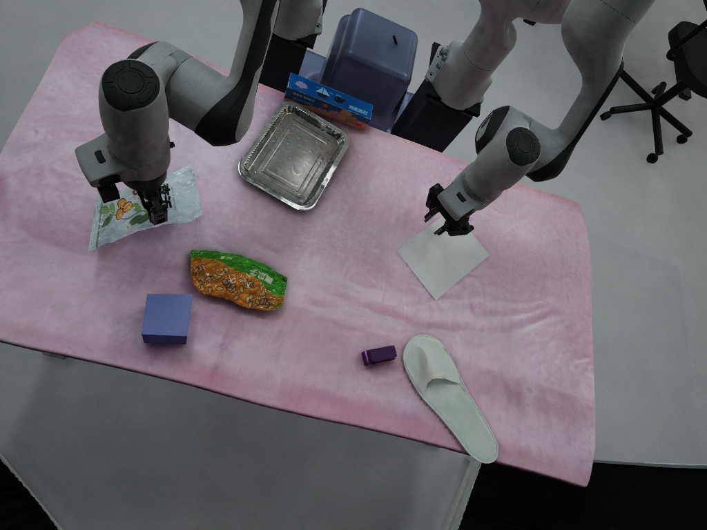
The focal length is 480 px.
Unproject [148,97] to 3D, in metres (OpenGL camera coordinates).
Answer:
(-0.263, 0.214, -0.611)

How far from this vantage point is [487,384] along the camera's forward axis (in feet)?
3.536

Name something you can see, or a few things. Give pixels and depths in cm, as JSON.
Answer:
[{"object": "blue cracker box", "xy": [349, 105], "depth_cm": 116.6}, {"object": "purple block", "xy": [387, 353], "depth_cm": 98.2}, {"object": "white slipper", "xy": [453, 406], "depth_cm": 102.5}, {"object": "white napkin", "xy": [442, 263], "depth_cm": 115.0}, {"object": "metallic tray", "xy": [288, 159], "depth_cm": 110.9}, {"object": "purple cube", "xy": [170, 312], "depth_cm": 84.1}]

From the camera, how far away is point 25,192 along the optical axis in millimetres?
898

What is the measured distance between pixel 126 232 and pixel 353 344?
19.35 inches

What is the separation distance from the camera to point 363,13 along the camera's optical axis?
132.2 cm

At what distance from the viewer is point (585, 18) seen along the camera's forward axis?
76.3 cm

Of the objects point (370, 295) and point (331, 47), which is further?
point (331, 47)

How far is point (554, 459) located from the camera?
106.7 cm

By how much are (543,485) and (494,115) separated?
3.408 ft

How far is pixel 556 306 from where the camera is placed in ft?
4.016

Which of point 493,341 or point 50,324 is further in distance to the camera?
point 493,341

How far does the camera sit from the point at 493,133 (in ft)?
2.915

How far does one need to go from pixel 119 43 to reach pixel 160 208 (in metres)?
0.522

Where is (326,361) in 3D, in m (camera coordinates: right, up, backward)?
(-0.056, -0.198, -0.974)

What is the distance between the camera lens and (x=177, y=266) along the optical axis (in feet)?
3.091

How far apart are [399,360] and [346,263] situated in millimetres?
242
